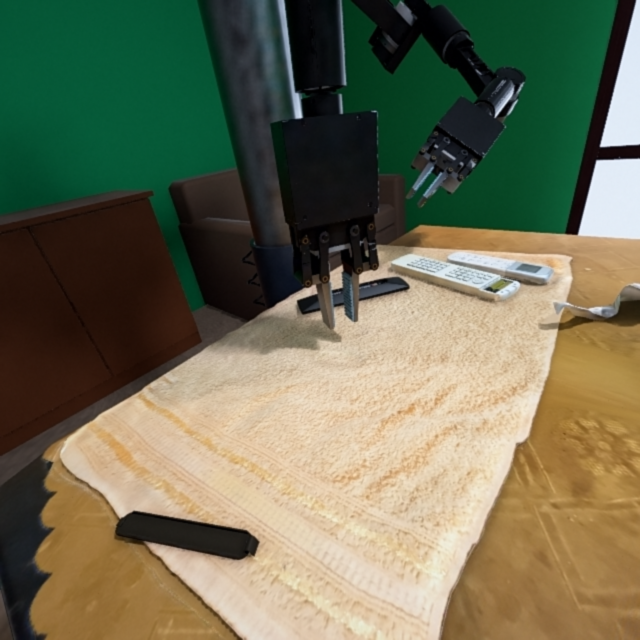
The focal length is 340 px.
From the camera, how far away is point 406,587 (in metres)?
0.202

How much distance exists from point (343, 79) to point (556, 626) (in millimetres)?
403

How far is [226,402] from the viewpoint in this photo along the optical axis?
368 millimetres

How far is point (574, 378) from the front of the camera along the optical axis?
334mm

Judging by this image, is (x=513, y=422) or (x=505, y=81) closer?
(x=513, y=422)

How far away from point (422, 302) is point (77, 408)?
5.892 feet

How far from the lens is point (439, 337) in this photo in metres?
0.417

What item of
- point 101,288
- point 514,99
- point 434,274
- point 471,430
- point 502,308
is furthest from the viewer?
point 101,288

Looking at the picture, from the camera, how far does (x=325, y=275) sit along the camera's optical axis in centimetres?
36.5

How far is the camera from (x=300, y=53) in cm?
27.5

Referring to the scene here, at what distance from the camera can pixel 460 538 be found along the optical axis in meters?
0.221

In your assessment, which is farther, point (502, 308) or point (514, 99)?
point (514, 99)

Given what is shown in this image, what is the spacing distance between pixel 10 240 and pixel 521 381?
5.663ft

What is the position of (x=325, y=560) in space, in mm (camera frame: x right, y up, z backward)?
(4, -158, -221)

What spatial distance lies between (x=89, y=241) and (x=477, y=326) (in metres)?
1.648

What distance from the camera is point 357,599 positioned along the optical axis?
0.200m

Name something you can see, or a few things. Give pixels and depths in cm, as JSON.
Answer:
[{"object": "long black bar", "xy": [221, 537], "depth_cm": 24.0}, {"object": "white remote", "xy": [412, 264], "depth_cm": 58.5}, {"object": "long black slab", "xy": [386, 289], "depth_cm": 53.0}, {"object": "crumpled white strip", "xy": [597, 314], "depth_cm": 40.0}]

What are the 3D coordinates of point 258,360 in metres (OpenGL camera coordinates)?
(-0.078, -0.052, -0.428)
